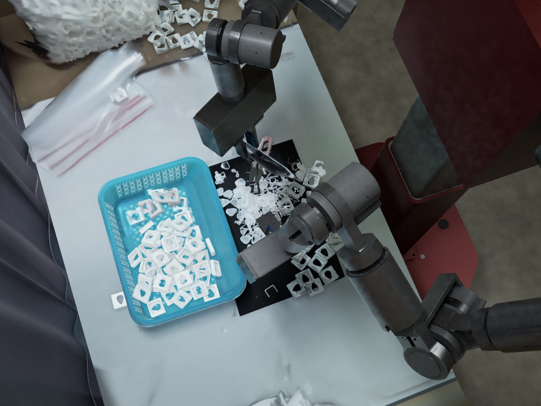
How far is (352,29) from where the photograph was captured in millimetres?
2258

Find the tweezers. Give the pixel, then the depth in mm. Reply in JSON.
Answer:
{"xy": [253, 153], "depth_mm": 1155}

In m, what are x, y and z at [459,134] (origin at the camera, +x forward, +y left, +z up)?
(0.849, -0.254, 0.092)

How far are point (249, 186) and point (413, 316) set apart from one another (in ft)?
1.820

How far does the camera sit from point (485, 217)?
2.048m

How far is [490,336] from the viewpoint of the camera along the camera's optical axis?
745 millimetres

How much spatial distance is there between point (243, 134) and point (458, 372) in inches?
47.06

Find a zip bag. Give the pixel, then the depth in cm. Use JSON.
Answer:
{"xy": [113, 132], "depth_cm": 127.4}

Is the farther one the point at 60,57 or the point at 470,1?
the point at 60,57

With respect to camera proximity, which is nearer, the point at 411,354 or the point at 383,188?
the point at 411,354

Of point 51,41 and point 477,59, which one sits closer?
point 477,59

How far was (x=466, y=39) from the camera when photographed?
2.478 ft

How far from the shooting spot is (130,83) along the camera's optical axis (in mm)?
1305

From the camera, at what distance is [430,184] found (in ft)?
3.573

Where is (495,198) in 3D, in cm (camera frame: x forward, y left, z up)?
(207.1, -73.9, 1.5)

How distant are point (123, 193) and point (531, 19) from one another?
0.811m

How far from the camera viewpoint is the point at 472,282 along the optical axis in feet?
6.482

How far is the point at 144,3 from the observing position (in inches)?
49.34

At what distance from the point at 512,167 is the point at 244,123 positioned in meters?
0.426
